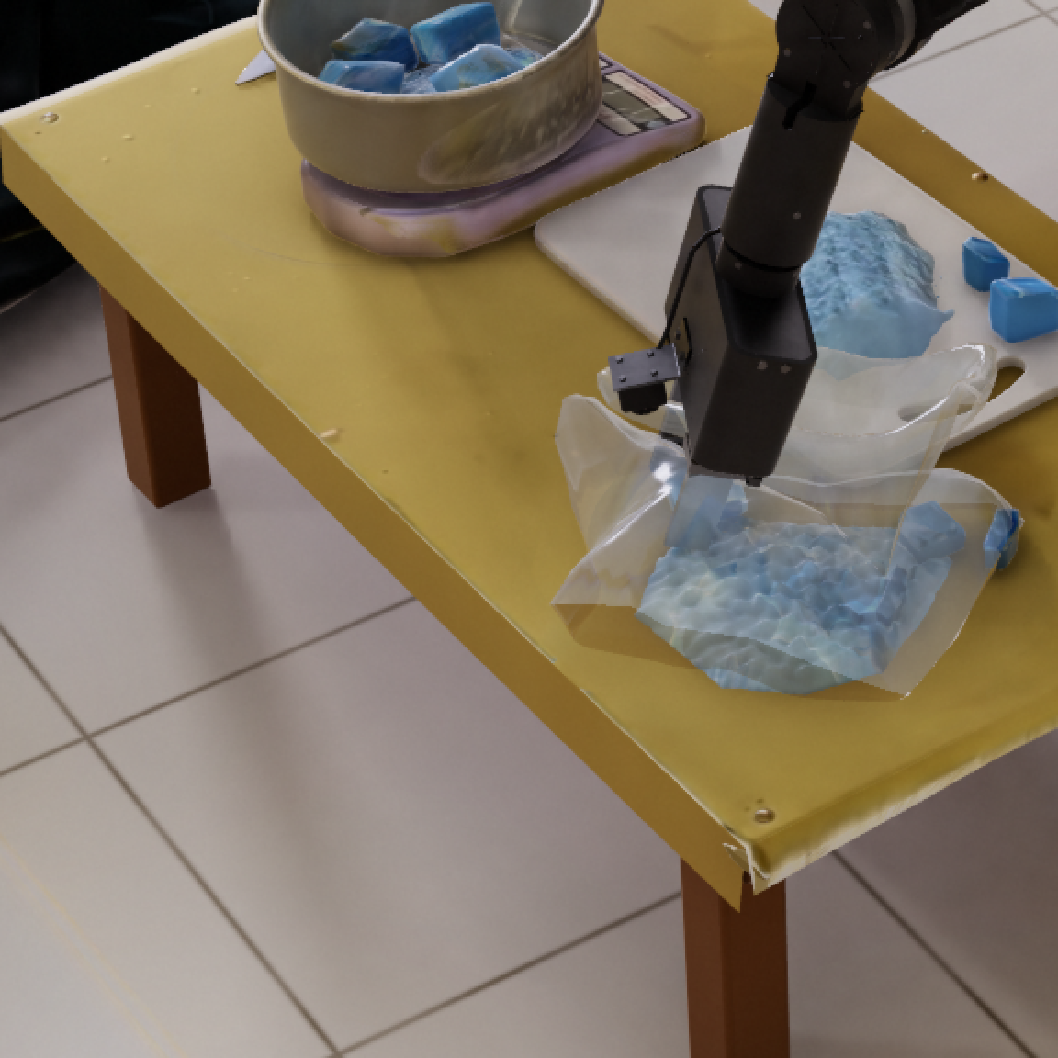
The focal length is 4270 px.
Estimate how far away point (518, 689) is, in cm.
217.7
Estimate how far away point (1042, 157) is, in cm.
289.4
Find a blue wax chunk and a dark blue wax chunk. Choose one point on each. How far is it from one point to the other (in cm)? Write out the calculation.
Blue wax chunk: pixel (1031, 318), depth ≈ 231.2 cm
Dark blue wax chunk: pixel (994, 263), depth ≈ 234.1 cm
Difference in the image plane ≈ 3.6 cm
Depth difference = 234.1 - 231.2 = 2.9 cm
Straight-line distance = √(difference in the image plane² + depth difference²) = √(3.6² + 2.9²) = 4.6 cm
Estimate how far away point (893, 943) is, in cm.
232.2
